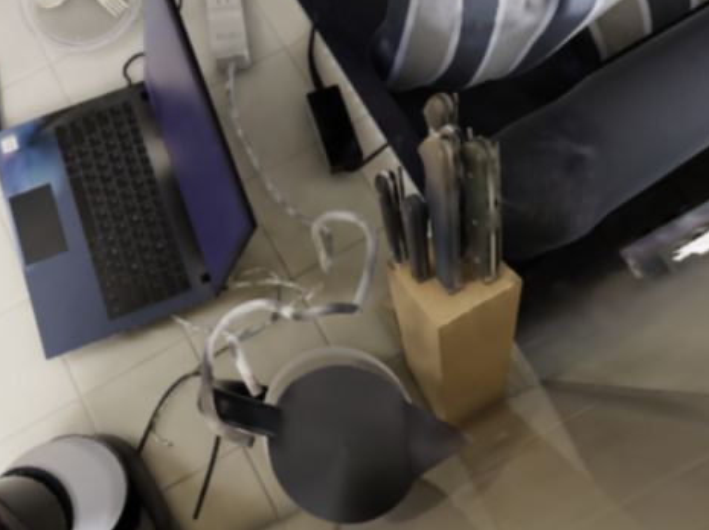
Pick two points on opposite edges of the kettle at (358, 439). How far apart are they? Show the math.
Physical size ≈ 15.2 cm
Edge pixels: (289, 362), (406, 494)
Size in the image = √((406 - 289)² + (494 - 362)²) = 176 px
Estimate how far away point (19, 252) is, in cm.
60.1
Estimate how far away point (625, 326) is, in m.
0.640
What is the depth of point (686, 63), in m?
0.798
